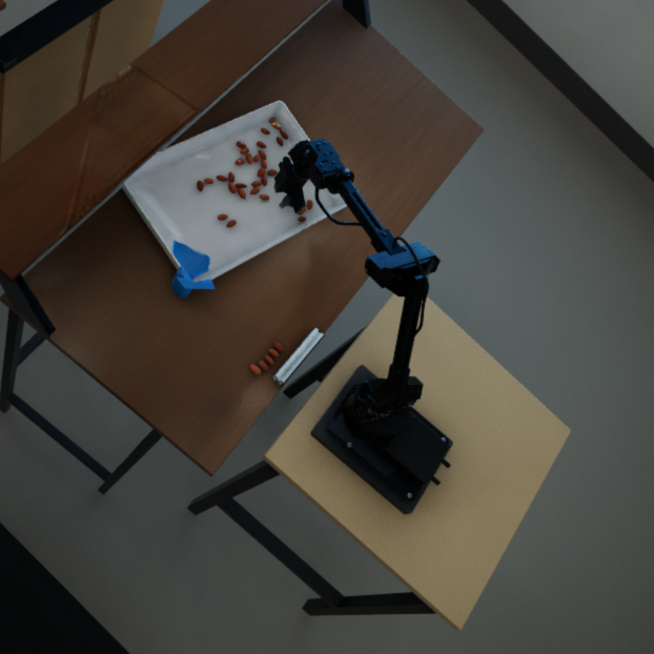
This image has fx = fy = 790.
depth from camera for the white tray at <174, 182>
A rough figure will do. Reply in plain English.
The white tray at <174, 182> has a depth from the camera of 1.4m.
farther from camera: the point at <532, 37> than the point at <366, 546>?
Yes.
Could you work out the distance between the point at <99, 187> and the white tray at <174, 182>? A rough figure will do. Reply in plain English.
distance from the point at <99, 187> to the white tray at <174, 182> is roughly 0.2m
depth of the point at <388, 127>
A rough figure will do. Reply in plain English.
From where the picture was taken, the point at <388, 127> is about 1.7m away.
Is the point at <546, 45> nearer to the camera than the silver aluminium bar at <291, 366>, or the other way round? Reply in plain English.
From the camera's viewpoint, the closer of the silver aluminium bar at <291, 366> and the point at <546, 45> is the silver aluminium bar at <291, 366>.
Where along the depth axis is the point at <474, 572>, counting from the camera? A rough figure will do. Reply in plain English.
The point at <474, 572> sits 1.4m from the camera.
